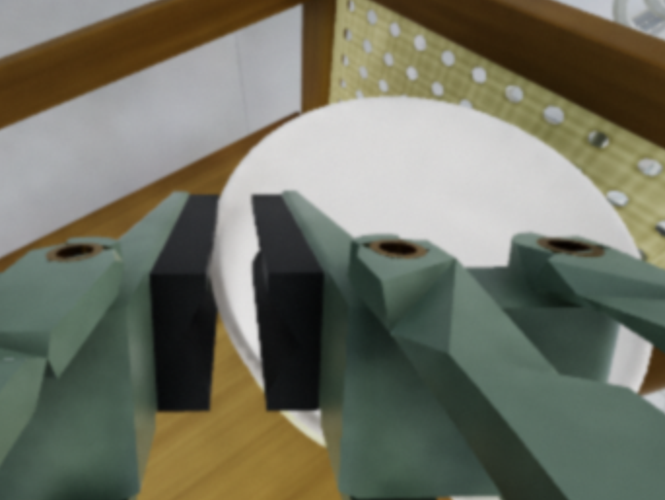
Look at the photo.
Of the surface at (518,2) and the surface at (59,216), the camera is closer to the surface at (518,2).
The camera sees the surface at (557,67) at a depth of 12.2 cm.
The camera sees the surface at (218,49) at a depth of 27.3 cm.
The depth of the surface at (454,123) is 11.0 cm.
